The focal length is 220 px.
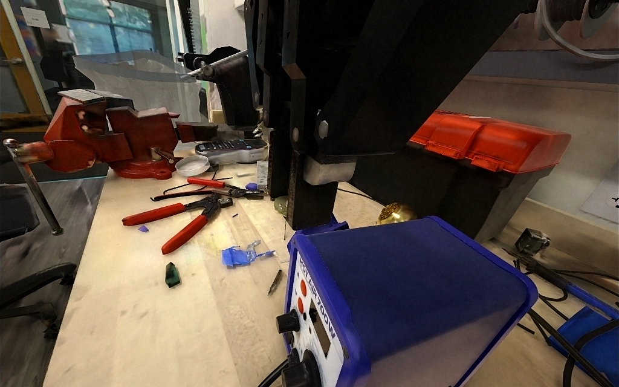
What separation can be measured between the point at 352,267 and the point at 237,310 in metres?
0.178

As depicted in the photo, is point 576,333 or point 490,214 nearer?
point 576,333

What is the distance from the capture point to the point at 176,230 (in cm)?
36.4

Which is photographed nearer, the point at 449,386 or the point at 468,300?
the point at 468,300

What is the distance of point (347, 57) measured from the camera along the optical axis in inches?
2.91

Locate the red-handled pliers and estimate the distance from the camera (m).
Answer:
(197, 226), 0.365 m

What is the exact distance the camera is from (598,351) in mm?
242

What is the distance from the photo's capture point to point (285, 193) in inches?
5.09

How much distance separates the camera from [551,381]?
0.230 metres

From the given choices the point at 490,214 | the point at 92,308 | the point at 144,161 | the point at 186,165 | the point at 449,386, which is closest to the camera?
the point at 449,386

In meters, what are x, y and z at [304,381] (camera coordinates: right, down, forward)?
(-0.003, 0.123, 0.146)

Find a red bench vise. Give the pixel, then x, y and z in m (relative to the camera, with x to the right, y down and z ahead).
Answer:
(153,149), at (-0.356, -0.101, 0.508)

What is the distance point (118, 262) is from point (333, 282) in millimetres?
314

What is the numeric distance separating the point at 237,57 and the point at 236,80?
0.095 metres

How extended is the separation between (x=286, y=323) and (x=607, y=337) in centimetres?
35.4

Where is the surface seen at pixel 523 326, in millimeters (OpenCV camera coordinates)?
(266, 165, 277)

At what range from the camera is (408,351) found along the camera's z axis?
0.116m

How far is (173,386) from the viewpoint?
0.622 feet

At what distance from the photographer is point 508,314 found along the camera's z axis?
0.501 ft

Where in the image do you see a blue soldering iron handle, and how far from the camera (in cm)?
[575, 292], 33.4 cm

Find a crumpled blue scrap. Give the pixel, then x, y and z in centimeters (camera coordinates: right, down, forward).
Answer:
(251,256), at (-8.4, 9.1, 32.0)

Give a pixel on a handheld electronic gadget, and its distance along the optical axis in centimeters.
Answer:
[240,150], 63.1 centimeters
